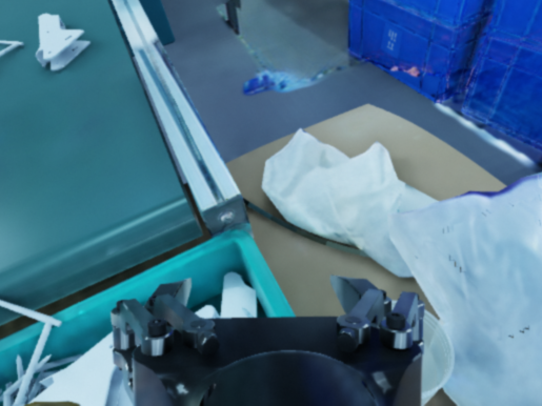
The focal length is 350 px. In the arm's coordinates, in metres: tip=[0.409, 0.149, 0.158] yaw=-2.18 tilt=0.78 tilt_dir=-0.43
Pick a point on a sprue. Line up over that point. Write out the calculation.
Sprue: at (23, 399)
Where the gripper would land: (279, 332)
Offset right in the image: about -0.227 m
Offset up in the image: about -0.038 m
Image right, in the arm's axes = (cos(yaw), sin(yaw)) = (cos(-2.18), sin(-2.18)) = (-0.572, -0.820)
Image up, in the arm's axes = (-sin(yaw), cos(yaw)) = (0.820, -0.572)
Move = offset right * image right + offset up * image up = -0.227 * (-0.572, -0.820) + (-0.038) * (0.820, -0.572) = (0.099, 0.208) m
New position = tip + move = (0.409, 0.149) + (0.099, 0.208) = (0.508, 0.357) m
Distance to move = sqrt(0.099^2 + 0.208^2) = 0.230 m
Already lined up (within 0.02 m)? 0.230 >= 0.02, so no
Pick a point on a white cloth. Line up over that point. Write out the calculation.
White cloth: at (361, 196)
Where the gripper would land: (279, 332)
Offset right in the image: about 0.105 m
Offset up in the image: about 0.143 m
Image right, in the arm's axes = (cos(yaw), sin(yaw)) = (cos(-2.18), sin(-2.18)) = (-0.572, -0.820)
Image up, in the arm's axes = (-sin(yaw), cos(yaw)) = (0.820, -0.572)
Move = offset right * image right + offset up * image up = 0.105 * (-0.572, -0.820) + 0.143 * (0.820, -0.572) = (0.057, -0.168) m
New position = tip + move = (0.409, 0.149) + (0.057, -0.168) = (0.466, -0.019) m
Distance to move = sqrt(0.057^2 + (-0.168)^2) = 0.177 m
Already lined up (within 0.02 m)? 0.177 >= 0.02, so no
